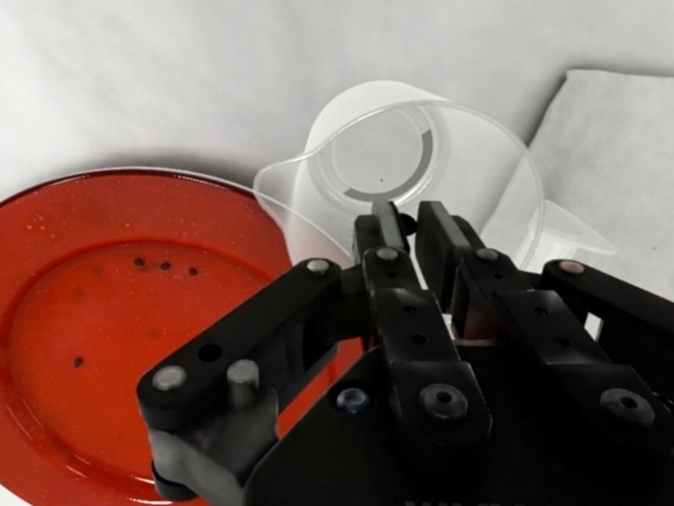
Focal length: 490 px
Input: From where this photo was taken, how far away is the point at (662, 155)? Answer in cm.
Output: 21.1
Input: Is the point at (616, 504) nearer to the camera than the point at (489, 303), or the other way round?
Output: point at (616, 504)
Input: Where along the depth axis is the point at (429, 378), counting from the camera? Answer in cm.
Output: 7.9
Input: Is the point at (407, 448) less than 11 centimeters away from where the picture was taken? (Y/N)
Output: Y
